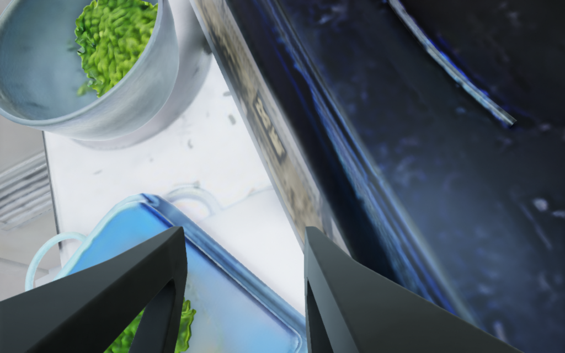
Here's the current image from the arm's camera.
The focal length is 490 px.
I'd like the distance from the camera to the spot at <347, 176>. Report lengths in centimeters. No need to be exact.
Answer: 22
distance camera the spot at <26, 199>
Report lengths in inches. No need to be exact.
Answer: 41
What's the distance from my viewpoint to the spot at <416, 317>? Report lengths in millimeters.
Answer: 64
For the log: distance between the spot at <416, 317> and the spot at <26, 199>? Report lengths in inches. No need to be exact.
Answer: 45
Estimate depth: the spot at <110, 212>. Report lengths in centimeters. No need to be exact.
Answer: 37
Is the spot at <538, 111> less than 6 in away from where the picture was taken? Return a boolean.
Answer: False
